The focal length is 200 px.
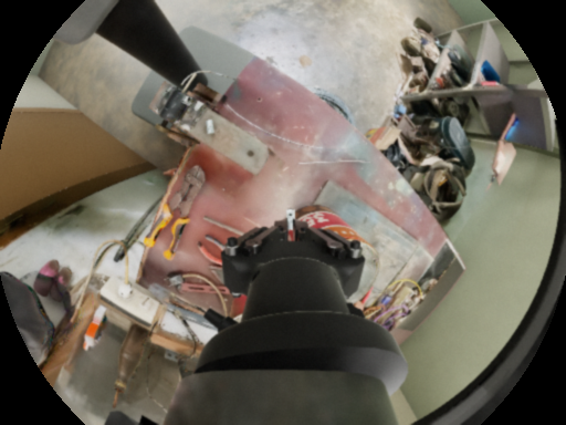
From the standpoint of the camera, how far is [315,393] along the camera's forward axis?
24 mm

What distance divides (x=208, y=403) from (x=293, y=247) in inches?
4.47

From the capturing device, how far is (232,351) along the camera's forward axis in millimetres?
36

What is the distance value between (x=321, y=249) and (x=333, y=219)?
214 mm

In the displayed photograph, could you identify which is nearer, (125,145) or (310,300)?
(310,300)

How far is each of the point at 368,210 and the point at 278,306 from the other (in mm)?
430

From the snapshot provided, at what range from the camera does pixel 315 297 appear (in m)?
0.064

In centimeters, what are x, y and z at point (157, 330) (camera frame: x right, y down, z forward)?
(-30.0, 28.1, 35.3)

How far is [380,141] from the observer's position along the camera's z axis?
3.242ft

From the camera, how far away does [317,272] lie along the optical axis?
0.268 ft

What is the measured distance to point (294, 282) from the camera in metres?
0.072

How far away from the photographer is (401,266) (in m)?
0.531

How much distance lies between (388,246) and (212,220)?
1.474 feet

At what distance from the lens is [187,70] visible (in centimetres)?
50.4

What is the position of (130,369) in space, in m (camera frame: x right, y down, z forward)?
(-0.310, 0.319, 0.231)

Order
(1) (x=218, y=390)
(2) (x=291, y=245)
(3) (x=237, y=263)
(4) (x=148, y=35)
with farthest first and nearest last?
(4) (x=148, y=35)
(2) (x=291, y=245)
(3) (x=237, y=263)
(1) (x=218, y=390)

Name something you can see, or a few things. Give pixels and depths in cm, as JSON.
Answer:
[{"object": "grey board", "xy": [417, 258], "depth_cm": 53.6}, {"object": "cream power outlet box", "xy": [146, 313], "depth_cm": 32.1}]

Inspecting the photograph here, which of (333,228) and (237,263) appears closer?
(237,263)
